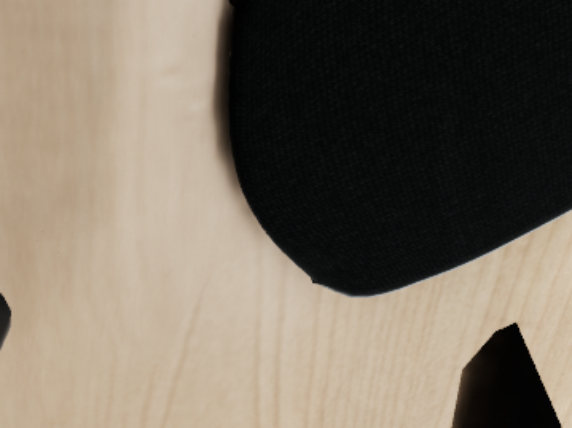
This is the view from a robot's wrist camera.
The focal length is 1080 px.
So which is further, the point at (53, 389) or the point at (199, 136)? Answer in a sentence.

Of the point at (53, 389) and the point at (199, 136), the one farther from the camera is the point at (53, 389).

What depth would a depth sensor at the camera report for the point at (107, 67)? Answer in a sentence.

The distance from the camera to the point at (107, 67) is 14.2 centimetres.

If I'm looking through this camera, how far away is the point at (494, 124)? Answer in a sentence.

The distance from the camera to the point at (494, 124) comes out to 16.8 centimetres.

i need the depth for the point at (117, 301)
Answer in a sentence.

The photo places the point at (117, 301) at a depth of 17.3 centimetres.

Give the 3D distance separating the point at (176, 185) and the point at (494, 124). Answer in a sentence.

The distance from the point at (176, 185) to the point at (494, 124) is 5.0 centimetres.

